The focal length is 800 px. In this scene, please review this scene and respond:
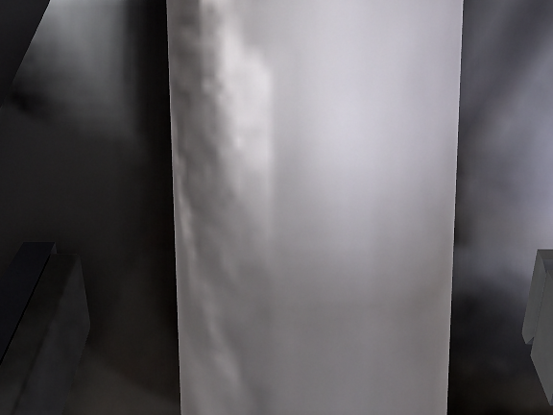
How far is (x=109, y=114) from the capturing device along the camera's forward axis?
119 mm

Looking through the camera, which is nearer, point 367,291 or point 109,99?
point 367,291

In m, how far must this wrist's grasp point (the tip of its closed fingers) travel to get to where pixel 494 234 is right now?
0.033

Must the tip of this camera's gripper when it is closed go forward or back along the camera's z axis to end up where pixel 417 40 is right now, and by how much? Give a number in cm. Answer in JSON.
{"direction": "back", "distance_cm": 1.9}

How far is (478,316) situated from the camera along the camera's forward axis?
0.115m

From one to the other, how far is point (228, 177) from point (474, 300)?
0.168 ft

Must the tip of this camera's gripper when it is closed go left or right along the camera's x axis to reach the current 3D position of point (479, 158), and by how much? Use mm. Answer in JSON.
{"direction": "right", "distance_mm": 24}

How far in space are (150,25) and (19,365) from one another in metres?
0.059

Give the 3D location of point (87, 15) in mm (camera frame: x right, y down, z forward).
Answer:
(-28, -28, 118)

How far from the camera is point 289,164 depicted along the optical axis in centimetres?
7.5

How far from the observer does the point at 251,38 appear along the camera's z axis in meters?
0.074

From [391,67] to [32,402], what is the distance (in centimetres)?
4.5

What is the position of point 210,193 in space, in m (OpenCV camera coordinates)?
(-0.007, -0.001, 0.081)

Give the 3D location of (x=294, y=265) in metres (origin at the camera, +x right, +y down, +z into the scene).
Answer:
(0.002, 0.006, 0.077)

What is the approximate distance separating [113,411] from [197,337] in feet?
0.153

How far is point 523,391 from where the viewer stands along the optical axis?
0.377ft

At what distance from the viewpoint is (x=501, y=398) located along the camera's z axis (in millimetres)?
116

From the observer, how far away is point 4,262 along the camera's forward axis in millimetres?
126

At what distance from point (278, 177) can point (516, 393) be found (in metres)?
0.060

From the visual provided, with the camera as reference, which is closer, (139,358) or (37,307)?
(37,307)

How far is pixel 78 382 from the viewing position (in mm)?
126

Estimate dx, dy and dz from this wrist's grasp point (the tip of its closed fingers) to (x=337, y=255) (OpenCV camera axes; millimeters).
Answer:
(2, -5, -18)

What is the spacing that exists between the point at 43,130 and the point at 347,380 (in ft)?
0.218

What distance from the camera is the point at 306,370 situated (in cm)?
7.8

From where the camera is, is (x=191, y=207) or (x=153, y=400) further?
(x=153, y=400)
